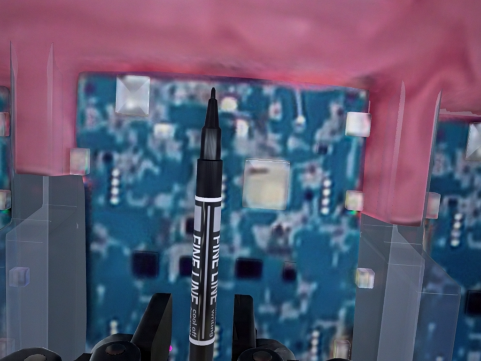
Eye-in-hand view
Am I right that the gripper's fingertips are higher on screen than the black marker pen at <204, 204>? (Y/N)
N.

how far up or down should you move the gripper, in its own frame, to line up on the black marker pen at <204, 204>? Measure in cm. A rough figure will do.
4 cm up.

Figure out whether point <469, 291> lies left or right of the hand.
Right.

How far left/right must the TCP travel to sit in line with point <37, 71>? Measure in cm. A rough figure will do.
6 cm left.

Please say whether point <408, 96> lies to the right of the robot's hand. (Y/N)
Y.

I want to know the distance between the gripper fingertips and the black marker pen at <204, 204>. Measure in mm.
Approx. 42 mm.

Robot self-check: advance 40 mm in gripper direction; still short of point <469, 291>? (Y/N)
N.

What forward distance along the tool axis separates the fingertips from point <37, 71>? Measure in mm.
Approx. 8 mm.

